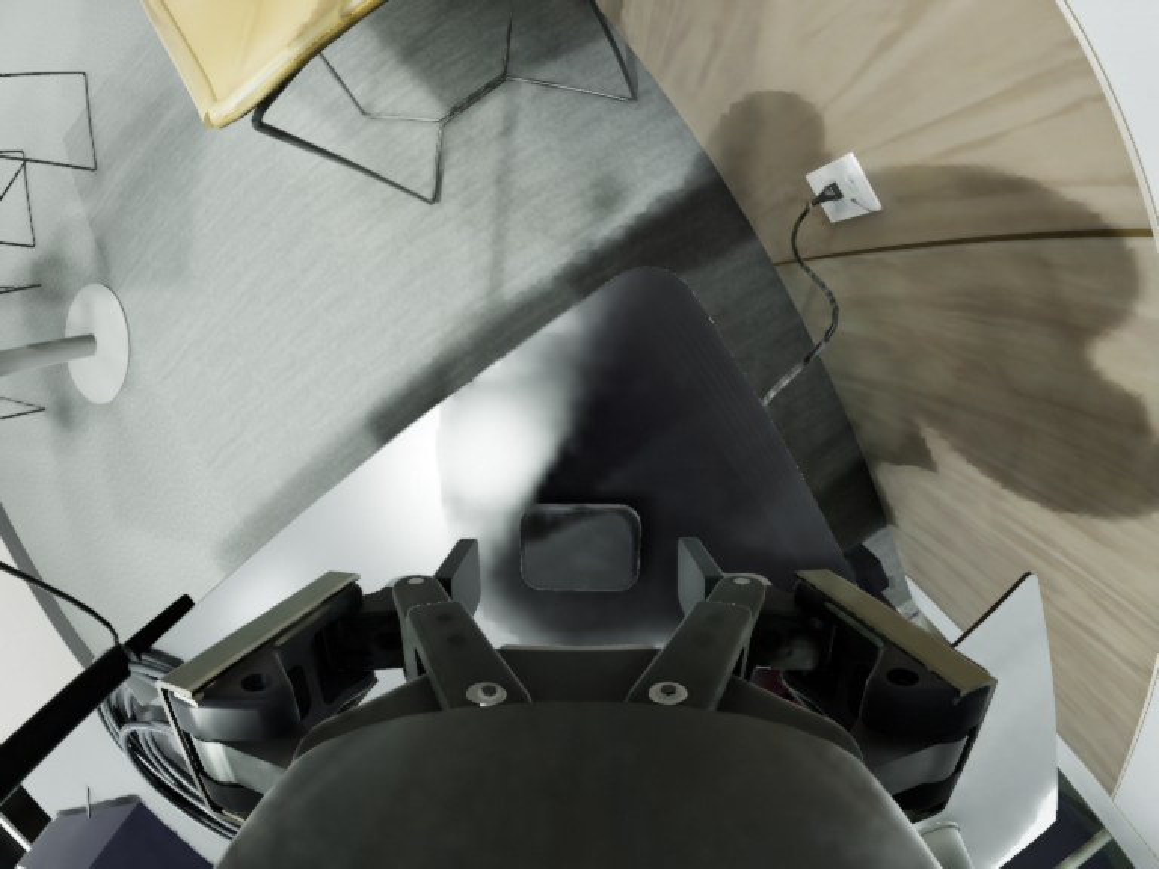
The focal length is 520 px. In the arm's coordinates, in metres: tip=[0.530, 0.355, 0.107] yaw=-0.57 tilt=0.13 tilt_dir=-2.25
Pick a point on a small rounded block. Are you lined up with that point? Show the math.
Small rounded block: pixel (551, 542)
Going straight down, the gripper lands at: (579, 557)
Gap right in the image ≈ -0.010 m
Gap up in the image ≈ 0.006 m
Image right, in the arm's axes = (cos(yaw), sin(yaw)) = (cos(-0.57), sin(-0.57)) = (0.842, -0.540)
Image up, in the arm's axes = (-sin(yaw), cos(yaw)) = (0.540, 0.842)
Move = gap right * image right + gap up * image up = -0.010 * (0.842, -0.540) + 0.006 * (0.540, 0.842) = (-0.005, 0.010) m
New position = tip + move = (0.530, 0.355) + (-0.005, 0.010) = (0.525, 0.365) m
Length of the move = sqrt((-0.005)^2 + 0.010^2) = 0.011 m
Lined up (within 0.02 m)? 0.011 < 0.02, so yes
